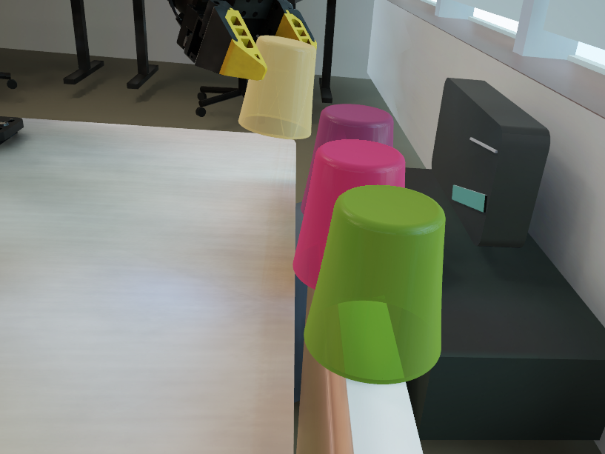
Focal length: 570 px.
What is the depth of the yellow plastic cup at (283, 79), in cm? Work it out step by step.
Physical size ~ 9.6 cm
Opposite edges: (272, 137), (292, 39)
Apparent size = sqrt((292 - 272)**2 + (137 - 39)**2) = 100 px
Distance from the camera = focal length * physical size / apparent size = 570 * 9.6 / 100 = 54.7 cm
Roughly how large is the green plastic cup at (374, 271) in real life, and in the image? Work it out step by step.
Physical size ~ 10.3 cm
Opposite edges: (371, 383), (377, 185)
Apparent size = sqrt((377 - 371)**2 + (383 - 185)**2) = 198 px
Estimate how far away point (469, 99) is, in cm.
162.2
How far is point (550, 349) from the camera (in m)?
1.268
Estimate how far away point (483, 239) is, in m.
1.481
